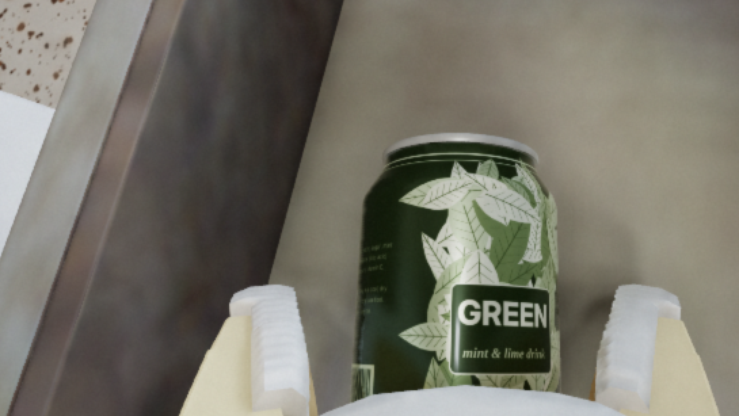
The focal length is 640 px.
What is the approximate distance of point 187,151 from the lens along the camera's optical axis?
20.2 cm

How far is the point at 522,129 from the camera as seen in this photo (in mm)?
253

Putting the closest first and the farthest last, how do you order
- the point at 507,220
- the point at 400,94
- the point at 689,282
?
the point at 507,220 < the point at 689,282 < the point at 400,94

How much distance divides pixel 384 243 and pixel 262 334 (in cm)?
5.2

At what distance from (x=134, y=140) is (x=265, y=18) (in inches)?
2.86

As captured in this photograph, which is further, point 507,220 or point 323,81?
point 323,81

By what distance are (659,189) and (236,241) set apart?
158 millimetres

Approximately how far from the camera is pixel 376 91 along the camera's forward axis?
27.4 centimetres

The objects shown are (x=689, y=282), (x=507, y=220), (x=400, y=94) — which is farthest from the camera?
(x=400, y=94)

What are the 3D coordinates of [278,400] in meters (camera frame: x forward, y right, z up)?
(0.130, -0.016, -0.037)

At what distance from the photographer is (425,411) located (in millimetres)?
79

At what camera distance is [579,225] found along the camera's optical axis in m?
0.24

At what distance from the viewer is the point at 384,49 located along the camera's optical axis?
0.909 ft

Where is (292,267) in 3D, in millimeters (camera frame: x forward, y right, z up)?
(267, -29, -23)

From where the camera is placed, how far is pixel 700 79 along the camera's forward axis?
0.777 ft

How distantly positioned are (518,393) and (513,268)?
0.11 m

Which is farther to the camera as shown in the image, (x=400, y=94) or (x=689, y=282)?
(x=400, y=94)

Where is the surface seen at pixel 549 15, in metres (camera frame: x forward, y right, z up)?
(0.260, 0.076, 0.081)

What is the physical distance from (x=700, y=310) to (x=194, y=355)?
17.6 cm

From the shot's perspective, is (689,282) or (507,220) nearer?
(507,220)

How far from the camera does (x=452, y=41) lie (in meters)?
0.27

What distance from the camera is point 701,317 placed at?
0.721 ft
